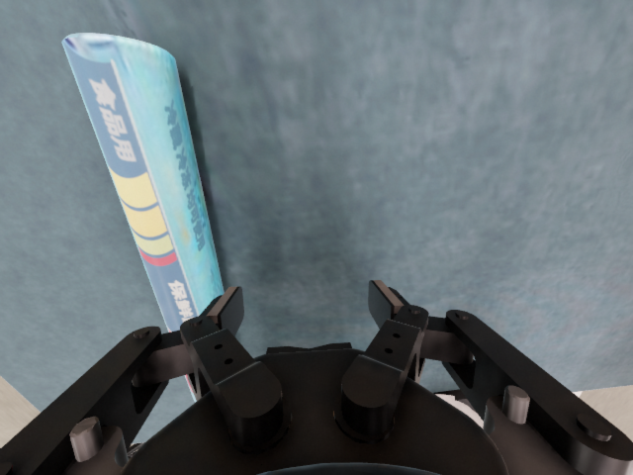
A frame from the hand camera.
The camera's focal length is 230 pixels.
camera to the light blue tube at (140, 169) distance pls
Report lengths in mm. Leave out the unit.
129
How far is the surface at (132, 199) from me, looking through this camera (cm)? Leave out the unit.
13.6
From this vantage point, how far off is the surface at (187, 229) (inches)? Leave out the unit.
6.0
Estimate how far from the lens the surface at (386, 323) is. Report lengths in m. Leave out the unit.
0.085
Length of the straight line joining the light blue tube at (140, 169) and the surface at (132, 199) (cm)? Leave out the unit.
2.0
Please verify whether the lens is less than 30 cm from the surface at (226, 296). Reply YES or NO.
YES.
